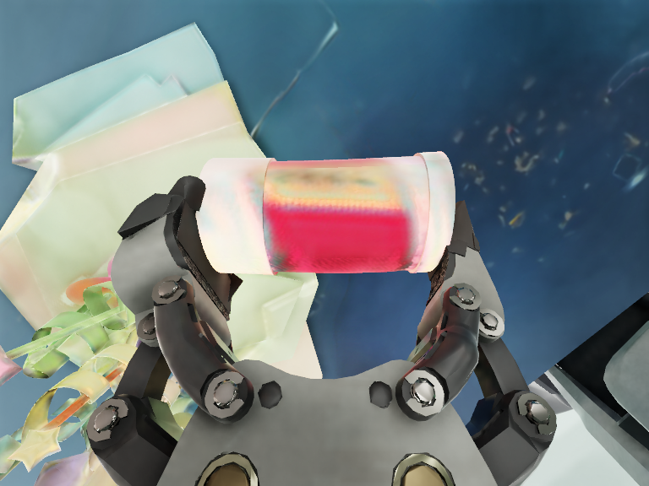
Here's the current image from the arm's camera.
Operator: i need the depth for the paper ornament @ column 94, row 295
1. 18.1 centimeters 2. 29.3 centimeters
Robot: 1.
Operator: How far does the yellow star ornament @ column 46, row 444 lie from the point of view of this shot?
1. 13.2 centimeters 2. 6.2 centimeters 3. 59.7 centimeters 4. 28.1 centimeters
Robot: 1.
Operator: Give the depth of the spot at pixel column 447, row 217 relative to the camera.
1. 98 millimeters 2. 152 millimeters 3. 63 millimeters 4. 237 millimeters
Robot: 1.
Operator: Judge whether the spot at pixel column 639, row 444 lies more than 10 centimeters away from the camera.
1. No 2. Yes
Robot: 2.
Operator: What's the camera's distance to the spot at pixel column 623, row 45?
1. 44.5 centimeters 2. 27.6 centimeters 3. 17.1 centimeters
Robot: 3.
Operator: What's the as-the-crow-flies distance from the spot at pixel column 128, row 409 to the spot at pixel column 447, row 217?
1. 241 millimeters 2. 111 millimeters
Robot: 2.
